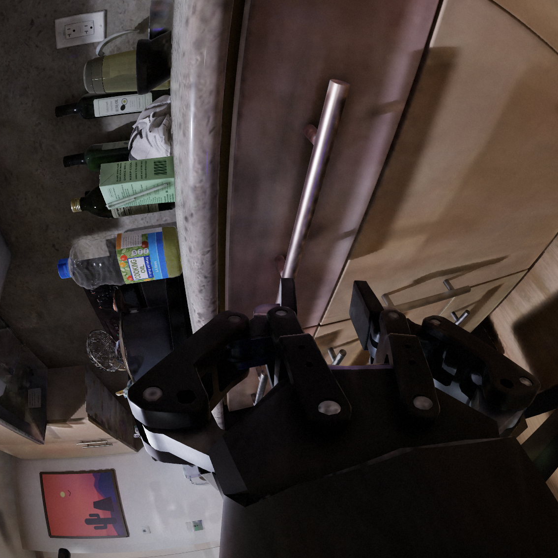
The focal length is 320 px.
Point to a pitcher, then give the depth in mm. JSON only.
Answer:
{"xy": [105, 75], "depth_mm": 458}

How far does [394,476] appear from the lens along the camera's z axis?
0.037 metres

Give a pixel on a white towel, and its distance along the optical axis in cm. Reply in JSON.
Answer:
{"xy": [148, 138], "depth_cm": 50.3}

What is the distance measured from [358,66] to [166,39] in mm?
402

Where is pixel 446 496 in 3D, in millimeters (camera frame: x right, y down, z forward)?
(22, 30, 31)

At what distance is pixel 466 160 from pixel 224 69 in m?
0.253

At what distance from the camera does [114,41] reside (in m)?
0.471

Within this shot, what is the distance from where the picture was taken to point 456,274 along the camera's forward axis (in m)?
0.457

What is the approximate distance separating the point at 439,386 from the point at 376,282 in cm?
27.5

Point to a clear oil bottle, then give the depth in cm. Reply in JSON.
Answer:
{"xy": [159, 244], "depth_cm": 58.7}

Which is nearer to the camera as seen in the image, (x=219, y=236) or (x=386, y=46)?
(x=386, y=46)

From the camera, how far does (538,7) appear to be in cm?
12.7

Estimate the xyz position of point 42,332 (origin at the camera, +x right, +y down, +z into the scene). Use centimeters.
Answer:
(-101.6, 24.1, 108.4)

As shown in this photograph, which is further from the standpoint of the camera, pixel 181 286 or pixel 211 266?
pixel 181 286

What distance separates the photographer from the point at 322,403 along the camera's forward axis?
0.247ft

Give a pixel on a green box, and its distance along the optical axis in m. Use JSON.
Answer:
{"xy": [125, 181], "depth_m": 0.375}

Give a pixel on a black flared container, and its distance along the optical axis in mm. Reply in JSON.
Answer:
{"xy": [153, 72], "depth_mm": 397}

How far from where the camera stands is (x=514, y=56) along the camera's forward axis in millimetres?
170

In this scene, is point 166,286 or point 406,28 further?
point 166,286

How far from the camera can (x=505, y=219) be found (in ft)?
1.231

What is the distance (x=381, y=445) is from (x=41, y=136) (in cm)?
88.2

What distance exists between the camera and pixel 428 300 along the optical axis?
418 mm
